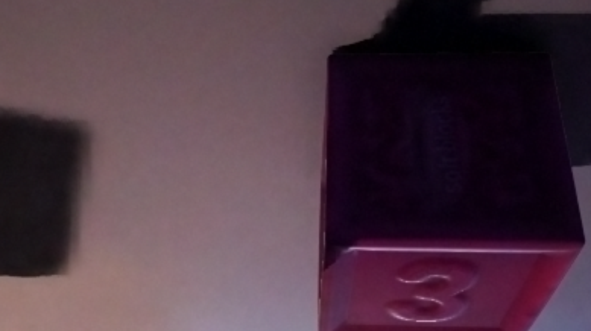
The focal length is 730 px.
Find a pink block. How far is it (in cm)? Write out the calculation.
Position in the image: (410, 134)
Opposite edges: (320, 198), (577, 198)
Apparent span = 577 - 320 = 257 px
True span ≈ 5.4 cm
Depth = focal length * true span / apparent span = 730 * 5.4 / 257 = 15.3 cm
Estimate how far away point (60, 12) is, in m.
0.173
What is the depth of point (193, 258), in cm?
27.7
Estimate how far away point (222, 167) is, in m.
0.225
